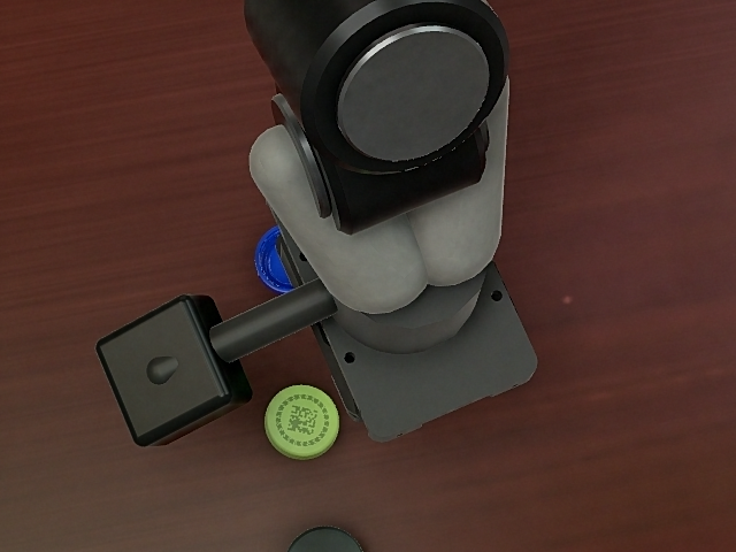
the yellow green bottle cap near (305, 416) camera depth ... 0.940 meters
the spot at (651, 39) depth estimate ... 0.993 meters
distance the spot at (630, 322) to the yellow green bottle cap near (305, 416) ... 0.145 meters
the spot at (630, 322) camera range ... 0.966 meters
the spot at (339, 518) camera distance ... 0.942 meters
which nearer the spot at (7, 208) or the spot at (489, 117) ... the spot at (489, 117)
